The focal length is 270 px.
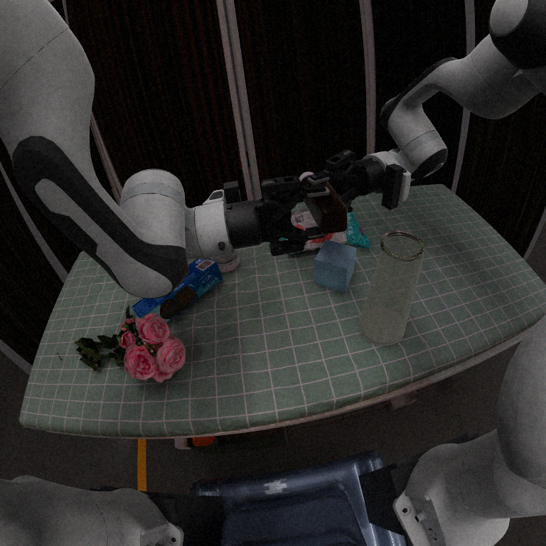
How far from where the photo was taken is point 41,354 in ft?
1.698

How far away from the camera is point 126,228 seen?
9.37 inches

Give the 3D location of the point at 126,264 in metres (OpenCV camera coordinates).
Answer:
(-0.155, -0.009, 0.263)

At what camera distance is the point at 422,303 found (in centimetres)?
53.3

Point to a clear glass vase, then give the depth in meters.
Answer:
(387, 284), 0.393 meters

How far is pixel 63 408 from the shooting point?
0.417 m

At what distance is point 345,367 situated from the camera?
0.457m

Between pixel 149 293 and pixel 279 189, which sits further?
pixel 279 189

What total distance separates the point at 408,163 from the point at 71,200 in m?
0.588

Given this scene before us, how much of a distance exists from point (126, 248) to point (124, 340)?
0.956 ft

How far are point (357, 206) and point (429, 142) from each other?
0.384 metres

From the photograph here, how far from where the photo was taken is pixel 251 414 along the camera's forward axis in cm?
41.3

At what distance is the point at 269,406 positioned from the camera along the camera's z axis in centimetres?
42.1

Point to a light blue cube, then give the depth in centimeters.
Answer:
(328,262), 54.7 centimeters

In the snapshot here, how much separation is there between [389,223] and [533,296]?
474 mm

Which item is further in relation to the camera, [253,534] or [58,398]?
[58,398]

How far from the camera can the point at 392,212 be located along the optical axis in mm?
782

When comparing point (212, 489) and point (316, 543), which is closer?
point (316, 543)

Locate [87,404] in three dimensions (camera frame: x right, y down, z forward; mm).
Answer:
(-380, 270, 427)

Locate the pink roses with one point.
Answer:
(145, 355)
